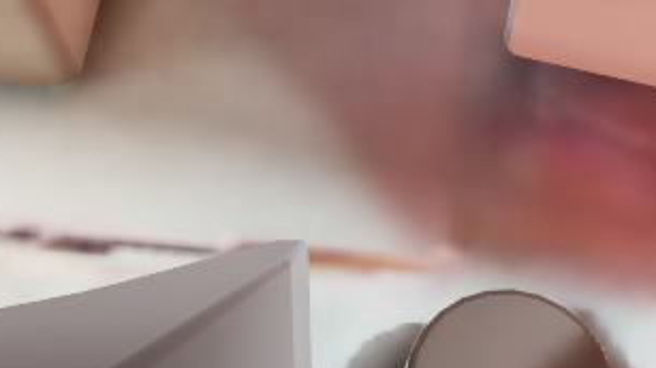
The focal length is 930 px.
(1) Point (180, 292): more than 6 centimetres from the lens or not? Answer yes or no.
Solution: No
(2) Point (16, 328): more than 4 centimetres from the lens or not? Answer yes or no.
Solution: No
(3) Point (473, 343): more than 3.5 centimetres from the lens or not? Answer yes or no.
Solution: Yes
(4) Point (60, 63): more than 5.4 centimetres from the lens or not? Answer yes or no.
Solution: Yes
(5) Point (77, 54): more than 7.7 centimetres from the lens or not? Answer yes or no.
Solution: Yes
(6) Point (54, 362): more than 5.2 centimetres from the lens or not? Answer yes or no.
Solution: No
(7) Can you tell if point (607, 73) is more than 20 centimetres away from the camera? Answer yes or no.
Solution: No
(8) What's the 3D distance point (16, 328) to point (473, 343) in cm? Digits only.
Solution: 5.0
